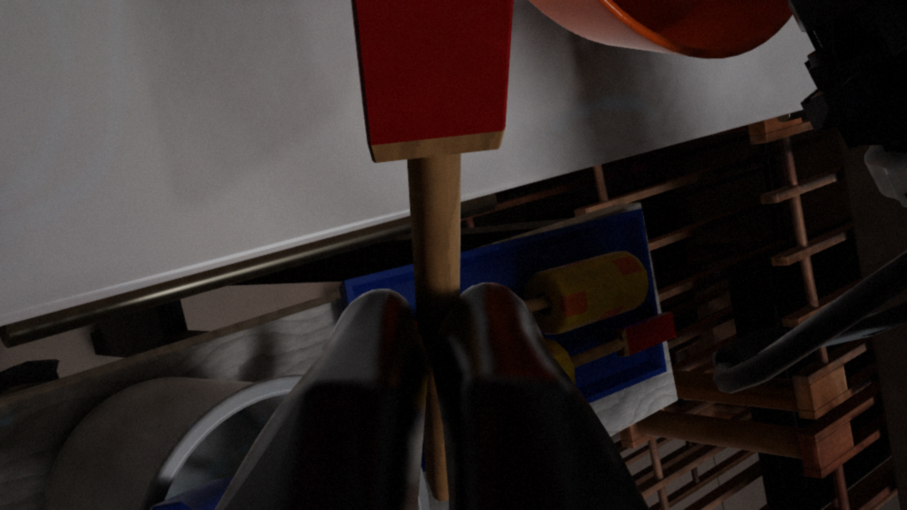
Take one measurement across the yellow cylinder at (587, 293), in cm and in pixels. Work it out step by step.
Real size ~ 2.7 cm
Edges: (577, 261), (596, 322)
Size in pixels = sqrt((596 - 577)**2 + (322 - 261)**2) = 64 px
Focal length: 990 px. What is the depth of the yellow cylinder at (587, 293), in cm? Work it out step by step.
Depth = focal length * real size / size in pixels = 990 * 2.7 / 64 = 41.8 cm
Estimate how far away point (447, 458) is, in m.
0.094
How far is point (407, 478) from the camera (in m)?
0.086
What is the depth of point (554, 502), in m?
0.075
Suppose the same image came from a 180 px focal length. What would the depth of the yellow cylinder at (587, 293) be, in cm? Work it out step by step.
Depth = focal length * real size / size in pixels = 180 * 2.7 / 64 = 7.6 cm
